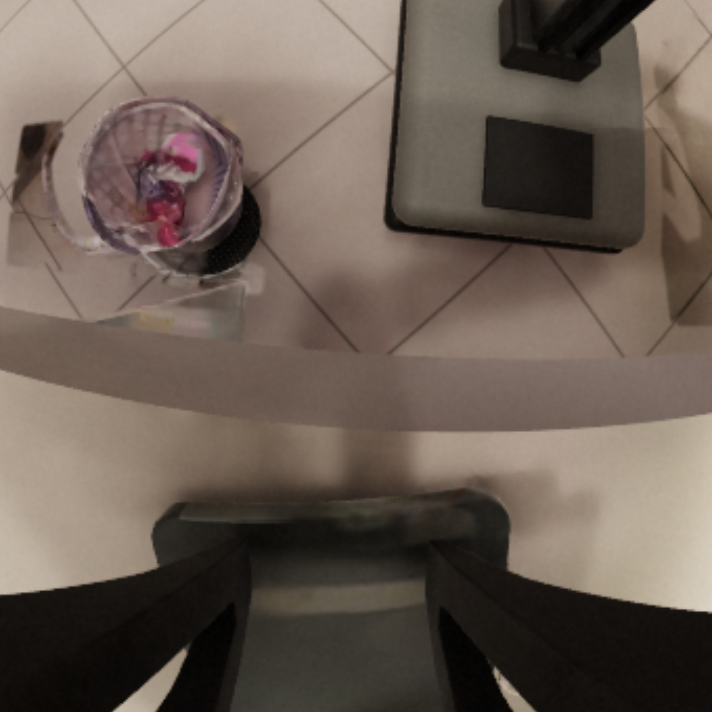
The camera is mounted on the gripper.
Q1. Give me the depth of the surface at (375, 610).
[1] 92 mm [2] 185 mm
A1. [1] 92 mm

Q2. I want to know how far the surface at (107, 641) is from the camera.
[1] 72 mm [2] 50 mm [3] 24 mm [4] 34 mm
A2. [4] 34 mm

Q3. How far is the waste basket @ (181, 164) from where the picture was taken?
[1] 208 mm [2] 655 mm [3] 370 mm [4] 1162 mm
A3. [2] 655 mm

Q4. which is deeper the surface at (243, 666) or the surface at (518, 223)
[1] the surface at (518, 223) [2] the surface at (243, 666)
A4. [1] the surface at (518, 223)

